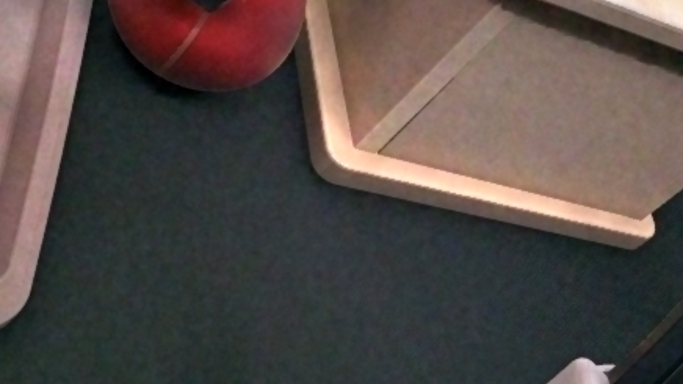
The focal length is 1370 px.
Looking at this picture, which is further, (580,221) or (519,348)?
(580,221)

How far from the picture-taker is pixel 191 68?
16.39 inches

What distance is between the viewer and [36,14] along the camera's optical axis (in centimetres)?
42.7

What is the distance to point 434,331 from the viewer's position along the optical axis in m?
0.450

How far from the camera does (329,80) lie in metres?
0.471

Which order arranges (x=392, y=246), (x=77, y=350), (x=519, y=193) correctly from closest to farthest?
(x=77, y=350) < (x=392, y=246) < (x=519, y=193)

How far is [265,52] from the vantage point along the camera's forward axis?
0.419 m

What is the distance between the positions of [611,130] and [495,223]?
56 millimetres

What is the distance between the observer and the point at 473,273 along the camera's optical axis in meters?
0.476

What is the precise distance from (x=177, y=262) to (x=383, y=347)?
0.072 meters

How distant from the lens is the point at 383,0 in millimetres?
462

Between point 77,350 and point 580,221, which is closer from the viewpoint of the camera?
point 77,350

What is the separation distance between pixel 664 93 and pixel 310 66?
120 mm

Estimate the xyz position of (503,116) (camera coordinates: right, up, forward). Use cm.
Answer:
(5.4, 2.5, 45.6)

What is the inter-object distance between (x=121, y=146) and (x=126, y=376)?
3.08 inches

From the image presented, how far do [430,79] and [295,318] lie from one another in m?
0.086

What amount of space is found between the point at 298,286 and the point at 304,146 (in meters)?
0.057

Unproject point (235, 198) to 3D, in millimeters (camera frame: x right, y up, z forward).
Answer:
(-33, -2, 435)

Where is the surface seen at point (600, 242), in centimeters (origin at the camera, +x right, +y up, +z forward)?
(9.9, -1.9, 52.1)

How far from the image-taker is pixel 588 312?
0.499 metres

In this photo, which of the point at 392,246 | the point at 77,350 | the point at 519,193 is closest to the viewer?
the point at 77,350

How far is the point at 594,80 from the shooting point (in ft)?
1.464

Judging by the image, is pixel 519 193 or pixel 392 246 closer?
pixel 392 246
